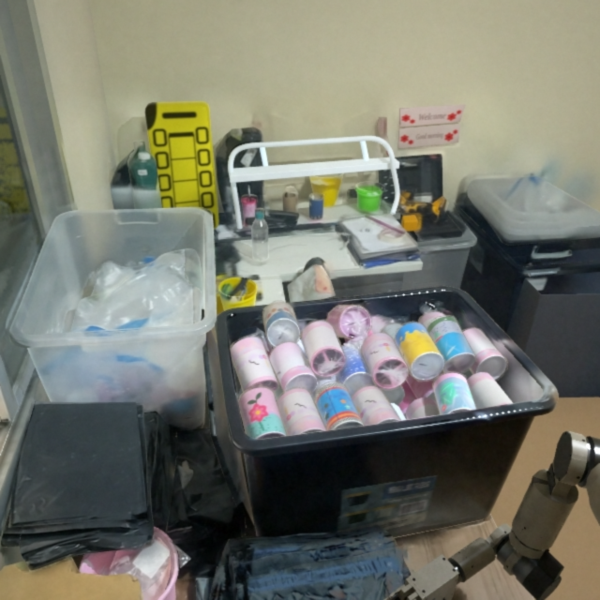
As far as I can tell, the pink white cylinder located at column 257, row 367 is 110.9 centimeters from the camera.
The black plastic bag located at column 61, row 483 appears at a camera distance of 110.6 centimeters.
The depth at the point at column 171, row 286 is 143.0 centimeters.
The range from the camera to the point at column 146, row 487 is 114.5 centimeters.
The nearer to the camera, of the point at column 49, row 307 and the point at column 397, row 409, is the point at column 397, row 409.
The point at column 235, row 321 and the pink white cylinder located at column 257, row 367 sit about 19.6 centimeters from each other.
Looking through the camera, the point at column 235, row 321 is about 127.6 centimeters away.
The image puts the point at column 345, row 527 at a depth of 113.6 centimeters.
